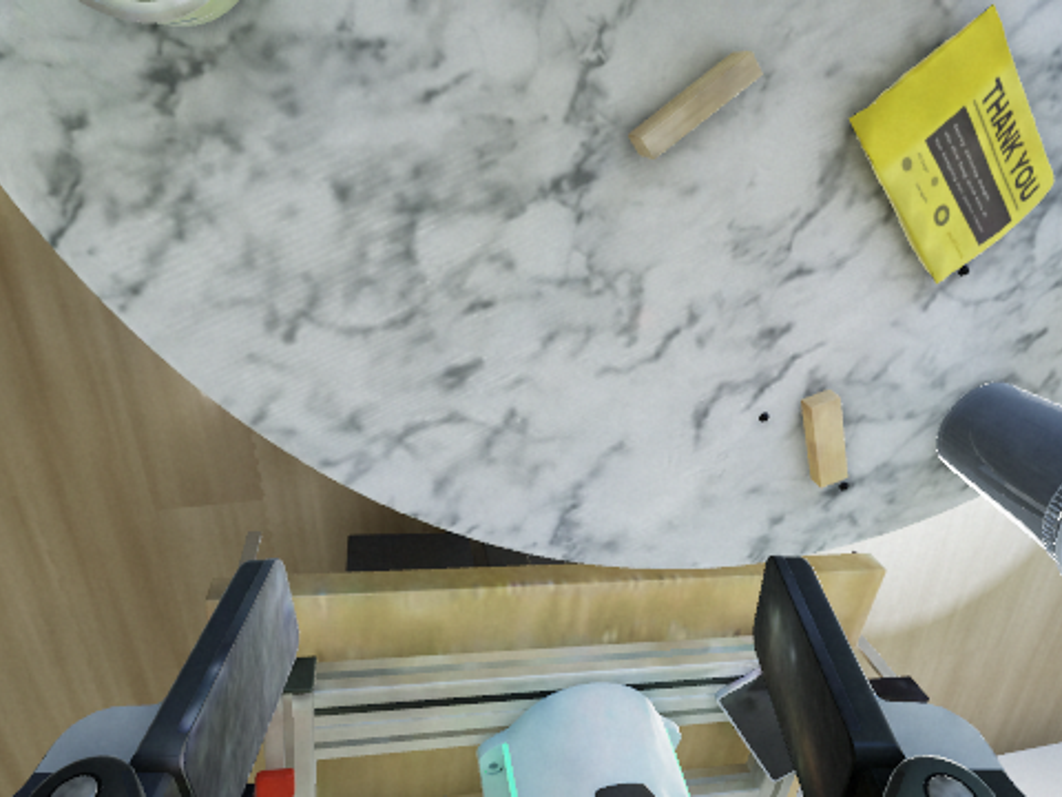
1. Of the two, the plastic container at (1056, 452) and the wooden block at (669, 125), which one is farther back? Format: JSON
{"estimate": "plastic container"}
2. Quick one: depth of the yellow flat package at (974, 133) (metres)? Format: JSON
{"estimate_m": 0.435}
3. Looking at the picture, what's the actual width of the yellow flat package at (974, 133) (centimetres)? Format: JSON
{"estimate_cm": 10.1}
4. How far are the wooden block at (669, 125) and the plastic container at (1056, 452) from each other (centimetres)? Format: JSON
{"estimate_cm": 34.0}
